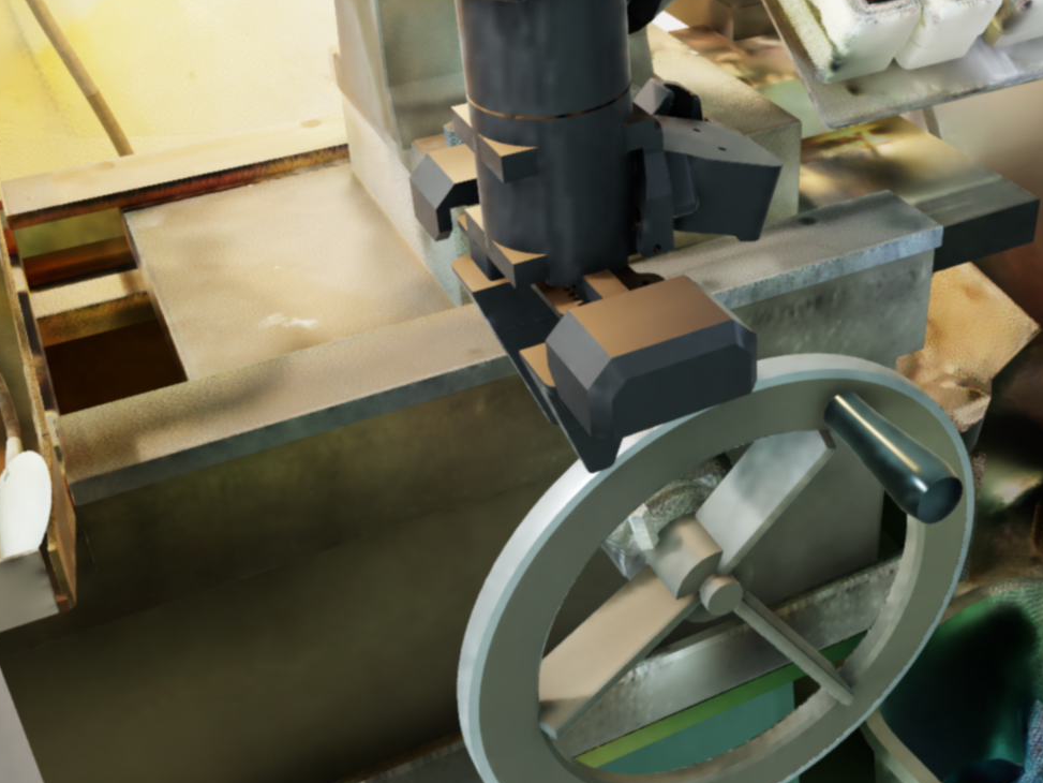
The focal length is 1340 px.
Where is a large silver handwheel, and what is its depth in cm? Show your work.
Pixel: (919, 438)
Edges: (465, 742), (969, 462)
Size in the image = √((969 − 465)² + (742 − 462)²) = 577 px
True size ≈ 27.4 cm
Depth = focal length × true size / size in the image = 1340 × 27.4 / 577 = 63.6 cm
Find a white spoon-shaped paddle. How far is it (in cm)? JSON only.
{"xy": [26, 470], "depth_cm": 48.3}
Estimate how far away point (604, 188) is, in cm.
45.9
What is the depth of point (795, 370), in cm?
57.5
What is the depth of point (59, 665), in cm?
58.3
